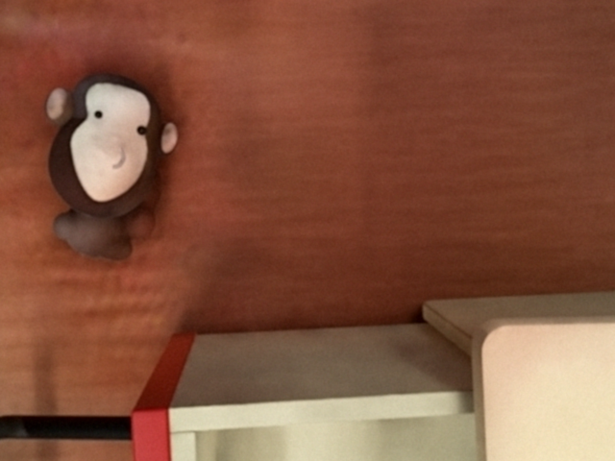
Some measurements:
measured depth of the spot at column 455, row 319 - 22.5 cm
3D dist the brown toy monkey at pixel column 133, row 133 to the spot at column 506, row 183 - 13.7 cm
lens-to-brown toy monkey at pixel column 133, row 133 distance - 22.3 cm
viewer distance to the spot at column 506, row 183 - 26.0 cm
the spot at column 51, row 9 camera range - 24.3 cm
